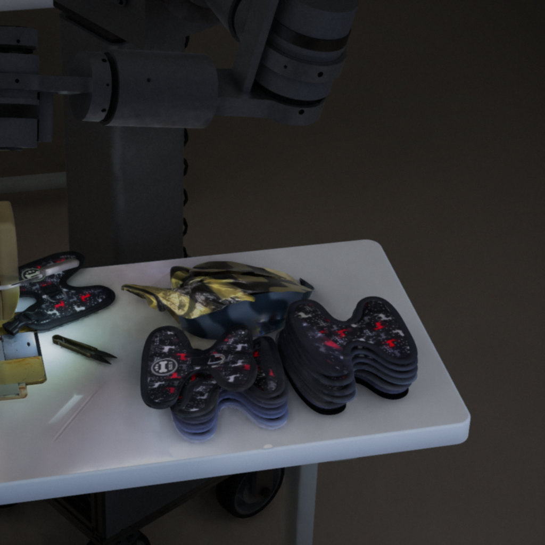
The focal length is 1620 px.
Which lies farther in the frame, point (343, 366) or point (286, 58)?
point (343, 366)

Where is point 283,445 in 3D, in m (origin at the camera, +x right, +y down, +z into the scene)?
(0.015, 0.239, 2.240)

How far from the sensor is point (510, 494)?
3240 millimetres

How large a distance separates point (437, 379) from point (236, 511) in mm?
841

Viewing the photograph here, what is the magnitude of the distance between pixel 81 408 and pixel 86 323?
7.93 inches

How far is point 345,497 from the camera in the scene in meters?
3.213

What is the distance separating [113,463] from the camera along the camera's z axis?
2195 mm

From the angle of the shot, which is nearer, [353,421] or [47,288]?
[353,421]

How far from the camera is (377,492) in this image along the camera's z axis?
322.9 cm

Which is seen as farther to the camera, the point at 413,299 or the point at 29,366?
the point at 413,299

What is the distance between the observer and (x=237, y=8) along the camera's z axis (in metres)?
2.169

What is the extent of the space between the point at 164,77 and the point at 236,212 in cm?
201.2

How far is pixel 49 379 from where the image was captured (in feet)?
7.672

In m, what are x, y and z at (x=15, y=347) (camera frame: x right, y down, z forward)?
(-0.380, 0.111, 2.397)

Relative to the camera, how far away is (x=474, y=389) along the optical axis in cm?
351.1

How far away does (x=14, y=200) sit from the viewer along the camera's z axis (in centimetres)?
406.4

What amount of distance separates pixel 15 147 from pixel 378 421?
2.170 feet
